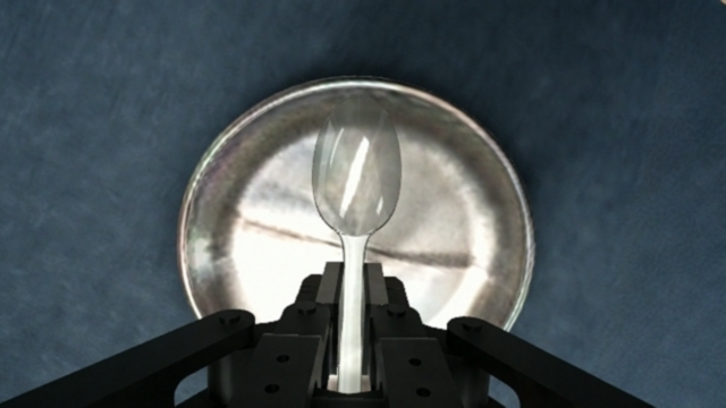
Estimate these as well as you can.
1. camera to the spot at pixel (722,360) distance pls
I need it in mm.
About 198 millimeters.
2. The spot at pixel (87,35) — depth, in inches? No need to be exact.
About 6 inches.
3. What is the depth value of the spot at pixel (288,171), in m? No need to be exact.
About 0.17 meters.
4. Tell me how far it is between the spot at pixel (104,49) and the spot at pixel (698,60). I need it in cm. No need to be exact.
About 22 centimeters.
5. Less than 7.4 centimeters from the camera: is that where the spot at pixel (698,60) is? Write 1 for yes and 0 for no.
0
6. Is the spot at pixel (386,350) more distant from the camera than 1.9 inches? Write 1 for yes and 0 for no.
1
